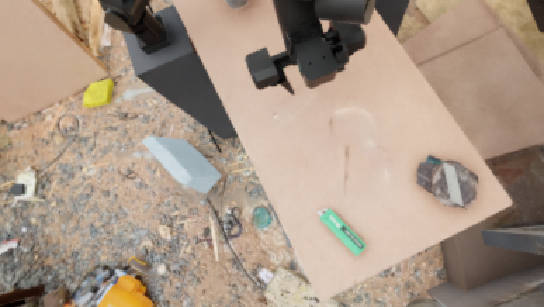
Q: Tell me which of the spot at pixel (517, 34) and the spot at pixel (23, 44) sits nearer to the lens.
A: the spot at pixel (517, 34)
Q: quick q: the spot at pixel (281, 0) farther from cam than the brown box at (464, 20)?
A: no
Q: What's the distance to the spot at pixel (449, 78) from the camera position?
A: 88.6 cm
